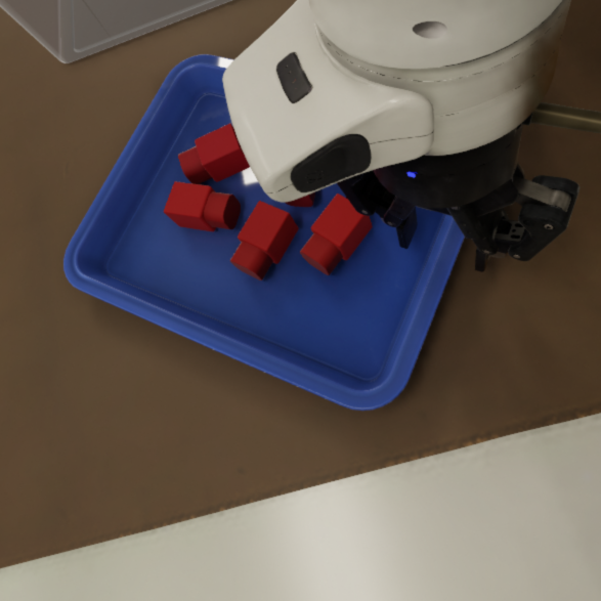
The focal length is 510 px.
The maximum extent of the red block at (184, 198) is roughly 0.065 m.
Width-wise, the red block at (184, 198) comes in at 0.042 m.
